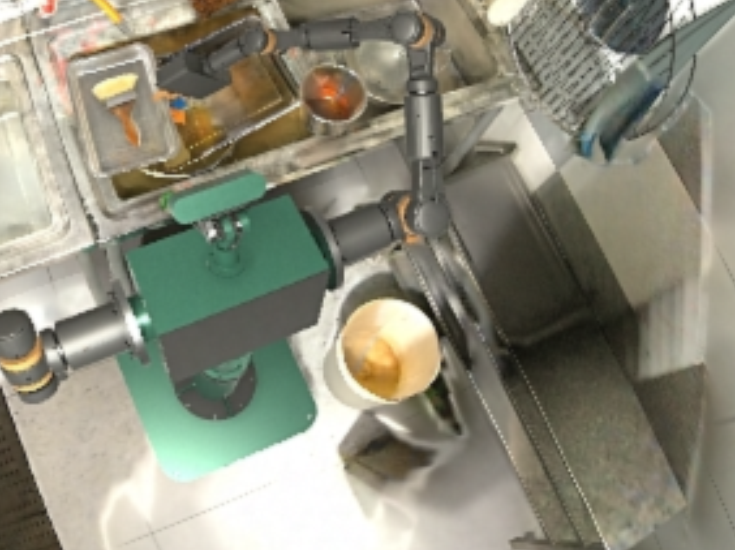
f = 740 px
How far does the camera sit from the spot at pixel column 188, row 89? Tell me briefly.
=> Maybe 4.8ft.
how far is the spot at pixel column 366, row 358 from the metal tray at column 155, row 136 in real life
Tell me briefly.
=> About 4.1ft.
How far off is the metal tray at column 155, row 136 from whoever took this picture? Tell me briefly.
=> 5.0ft or so.
